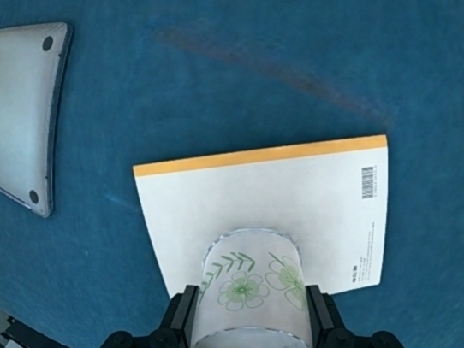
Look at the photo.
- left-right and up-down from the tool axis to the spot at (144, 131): left: 9 cm, up: 9 cm
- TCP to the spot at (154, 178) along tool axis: 8 cm
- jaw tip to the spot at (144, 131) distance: 16 cm
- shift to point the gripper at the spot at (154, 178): left: 8 cm, up: 5 cm
